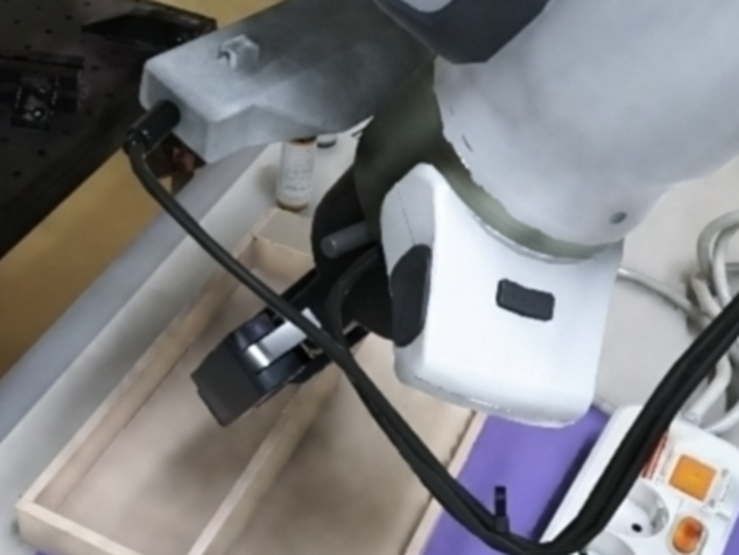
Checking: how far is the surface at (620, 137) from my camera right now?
~33.0cm
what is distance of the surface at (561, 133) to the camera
~34.0cm
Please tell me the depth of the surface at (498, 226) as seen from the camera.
~37.2cm
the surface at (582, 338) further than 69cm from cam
no
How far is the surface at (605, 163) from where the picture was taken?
~34.2cm
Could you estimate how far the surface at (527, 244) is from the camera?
~37.6cm
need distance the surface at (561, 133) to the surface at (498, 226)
~4.3cm
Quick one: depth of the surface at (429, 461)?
~36.9cm
